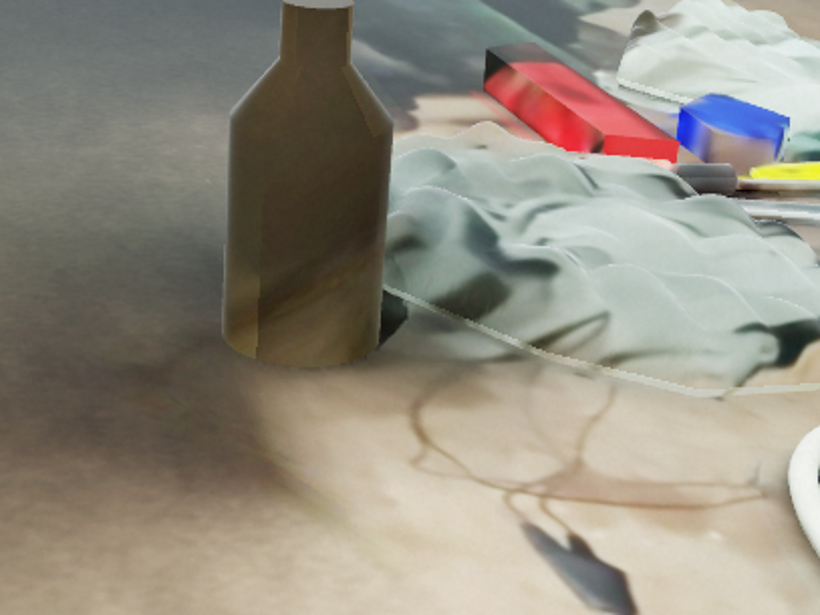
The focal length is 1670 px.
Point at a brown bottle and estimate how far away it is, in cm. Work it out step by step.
Position in the image: (305, 176)
Opposite edges: (227, 177), (390, 183)
Span in the image = √((390 - 227)² + (183 - 177)²) = 163 px
Real span ≈ 5.5 cm
Depth = focal length × real span / span in the image = 1670 × 5.5 / 163 = 56.3 cm
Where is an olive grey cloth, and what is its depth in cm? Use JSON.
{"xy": [496, 242], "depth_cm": 63.8}
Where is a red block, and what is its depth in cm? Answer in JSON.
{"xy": [617, 128], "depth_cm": 79.0}
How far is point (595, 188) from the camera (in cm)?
70.9
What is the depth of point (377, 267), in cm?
57.4
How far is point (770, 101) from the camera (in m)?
0.883
